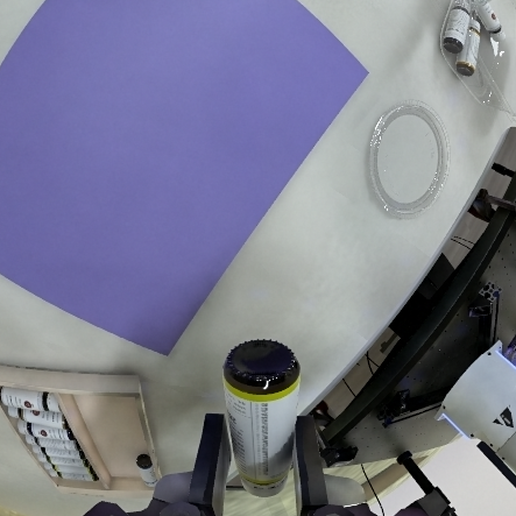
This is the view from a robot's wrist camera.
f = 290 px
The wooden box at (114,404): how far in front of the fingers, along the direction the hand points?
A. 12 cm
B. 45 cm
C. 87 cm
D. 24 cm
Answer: A. 12 cm
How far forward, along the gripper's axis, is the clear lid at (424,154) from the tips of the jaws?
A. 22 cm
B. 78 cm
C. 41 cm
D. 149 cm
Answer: A. 22 cm
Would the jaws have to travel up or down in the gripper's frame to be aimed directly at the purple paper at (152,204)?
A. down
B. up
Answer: B. up
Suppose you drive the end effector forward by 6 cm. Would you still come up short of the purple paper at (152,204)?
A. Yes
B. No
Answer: A. Yes
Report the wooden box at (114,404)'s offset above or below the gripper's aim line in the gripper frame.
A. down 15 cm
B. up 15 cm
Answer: A. down 15 cm
